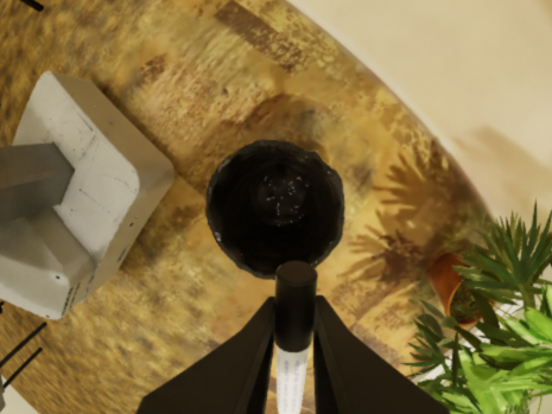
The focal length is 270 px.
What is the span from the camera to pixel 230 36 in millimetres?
657

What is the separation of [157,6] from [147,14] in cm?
4.1

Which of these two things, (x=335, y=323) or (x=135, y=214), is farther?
(x=135, y=214)

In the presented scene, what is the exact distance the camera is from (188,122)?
2.365ft

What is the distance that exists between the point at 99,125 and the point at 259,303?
27.33 inches

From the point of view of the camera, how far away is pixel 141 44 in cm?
67.2

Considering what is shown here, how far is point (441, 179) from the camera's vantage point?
705mm

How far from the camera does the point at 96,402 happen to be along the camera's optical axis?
111.4cm

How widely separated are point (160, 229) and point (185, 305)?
27.9 centimetres

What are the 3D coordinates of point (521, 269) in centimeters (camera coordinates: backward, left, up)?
(-23.3, -31.4, -8.3)

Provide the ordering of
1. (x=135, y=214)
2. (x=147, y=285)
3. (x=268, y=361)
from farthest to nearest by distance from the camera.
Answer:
(x=147, y=285) → (x=135, y=214) → (x=268, y=361)

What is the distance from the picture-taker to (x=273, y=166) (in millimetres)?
697

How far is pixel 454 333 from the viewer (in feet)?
2.713

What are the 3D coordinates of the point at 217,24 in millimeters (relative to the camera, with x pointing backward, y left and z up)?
(-650, 184, 535)

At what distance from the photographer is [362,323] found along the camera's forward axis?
2.718ft

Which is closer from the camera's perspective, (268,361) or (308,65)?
(268,361)

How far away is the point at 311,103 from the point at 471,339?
25.83 inches
